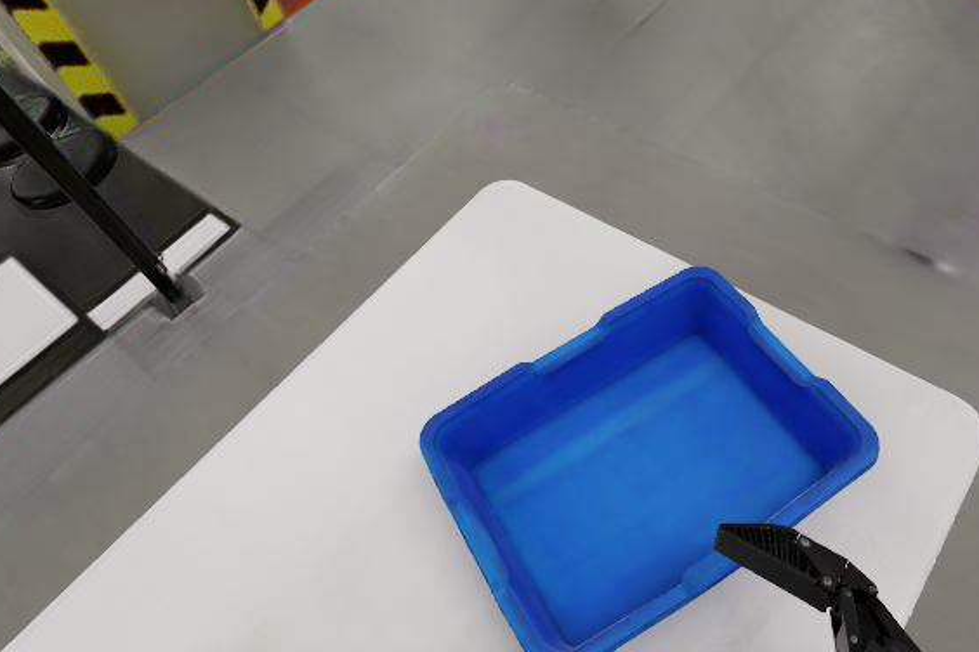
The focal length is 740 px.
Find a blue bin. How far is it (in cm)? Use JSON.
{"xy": [552, 448], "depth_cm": 69.8}
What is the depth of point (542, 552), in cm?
64.1
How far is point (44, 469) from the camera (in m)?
1.67
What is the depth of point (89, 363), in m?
1.84
